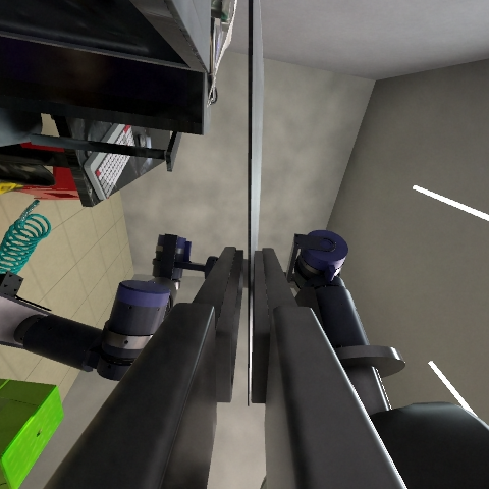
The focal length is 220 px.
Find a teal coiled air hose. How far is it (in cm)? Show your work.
Pixel: (36, 240)
Opposite edges: (13, 224), (36, 244)
Size in the image = sqrt((36 - 13)**2 + (244 - 224)**2) = 30 px
Actual size ~ 8.0 cm
Distance from the camera = focal length * actual size / size in the image = 220 * 8.0 / 30 = 58.7 cm
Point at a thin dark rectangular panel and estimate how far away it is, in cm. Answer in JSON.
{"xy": [251, 96], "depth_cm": 3.8}
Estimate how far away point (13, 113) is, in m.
0.51
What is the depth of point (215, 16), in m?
0.43
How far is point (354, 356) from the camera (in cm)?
31.4
